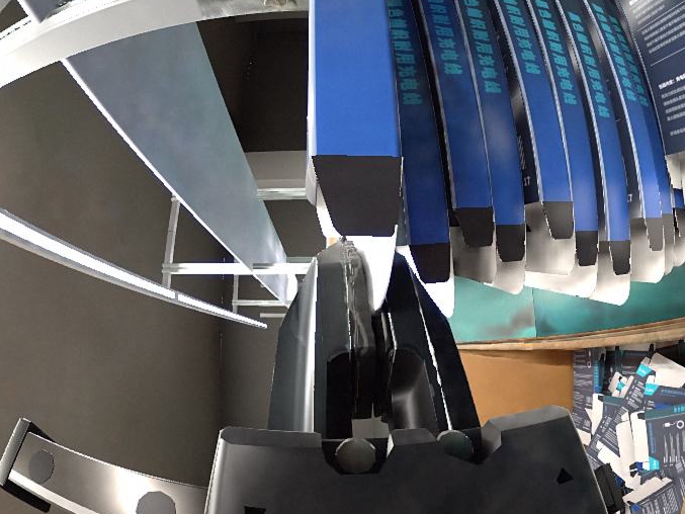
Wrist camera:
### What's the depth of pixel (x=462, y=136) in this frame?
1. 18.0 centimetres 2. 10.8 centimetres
2.

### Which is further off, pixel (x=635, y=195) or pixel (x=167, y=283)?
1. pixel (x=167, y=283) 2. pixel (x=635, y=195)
1.

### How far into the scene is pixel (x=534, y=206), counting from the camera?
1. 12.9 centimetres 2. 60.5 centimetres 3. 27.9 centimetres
1.

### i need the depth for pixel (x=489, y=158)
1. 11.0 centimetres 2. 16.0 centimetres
1.

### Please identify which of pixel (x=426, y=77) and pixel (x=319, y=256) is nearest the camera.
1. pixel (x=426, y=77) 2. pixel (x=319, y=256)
2.

